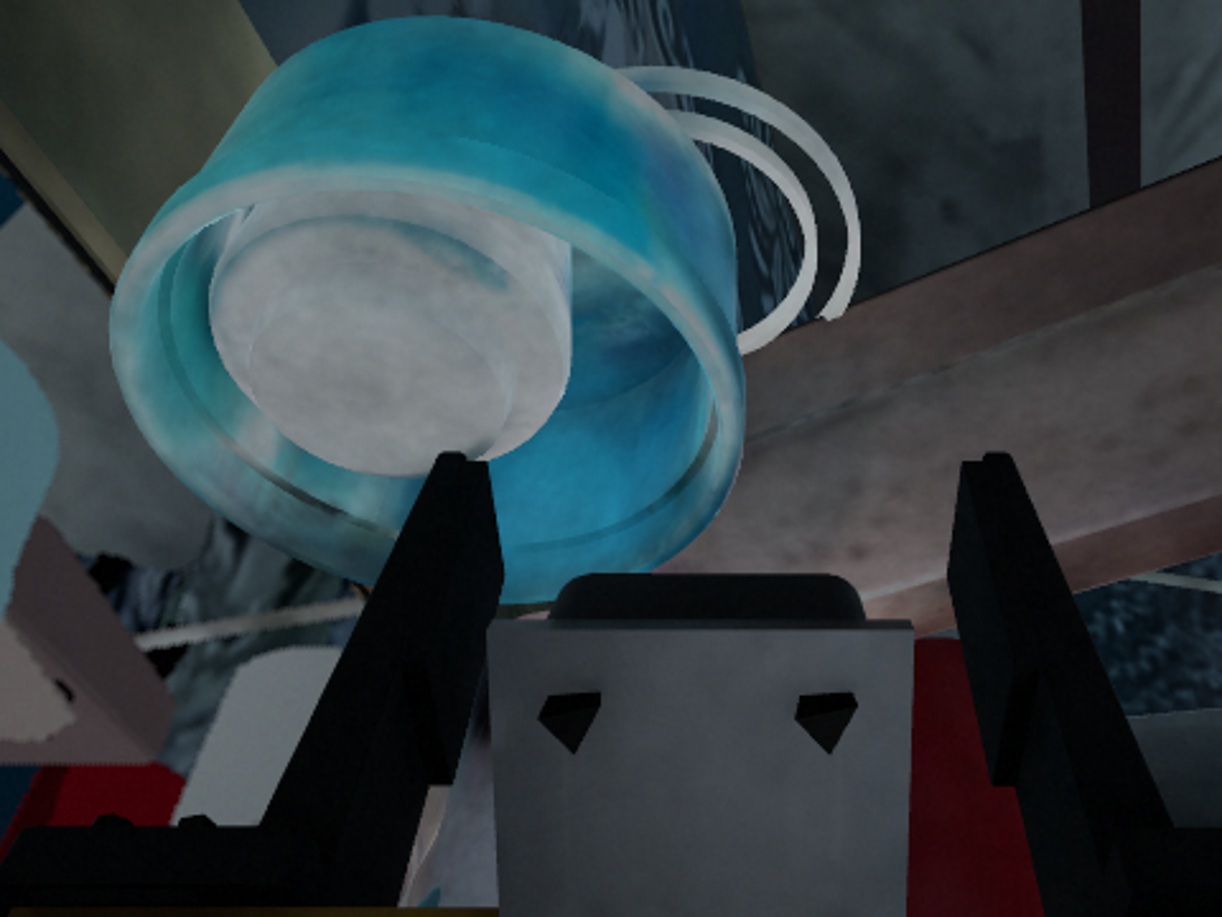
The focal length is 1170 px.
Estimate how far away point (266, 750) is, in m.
0.246
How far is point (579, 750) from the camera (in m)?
0.075
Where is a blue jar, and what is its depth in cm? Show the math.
Position in the image: (444, 240)
Endpoints: (224, 137), (740, 459)
Apparent span = sqrt((740 - 224)^2 + (459 - 137)^2) = 608 px
Real span: about 8.7 cm
Depth = focal length * real span / apparent span = 1170 * 8.7 / 608 = 16.7 cm
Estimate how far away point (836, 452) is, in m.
0.219
